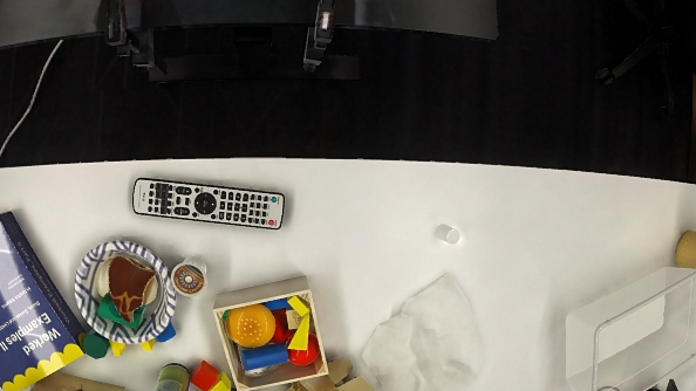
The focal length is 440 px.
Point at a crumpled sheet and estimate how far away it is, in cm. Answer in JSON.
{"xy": [417, 371], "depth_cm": 67.8}
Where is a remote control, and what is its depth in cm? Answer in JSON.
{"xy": [250, 201], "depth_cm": 58.3}
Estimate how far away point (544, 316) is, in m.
0.694
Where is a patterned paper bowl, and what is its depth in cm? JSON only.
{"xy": [154, 317], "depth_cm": 60.1}
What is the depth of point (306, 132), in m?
1.335
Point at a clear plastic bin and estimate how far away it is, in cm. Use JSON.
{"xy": [629, 345], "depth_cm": 73.7}
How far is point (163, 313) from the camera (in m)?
0.587
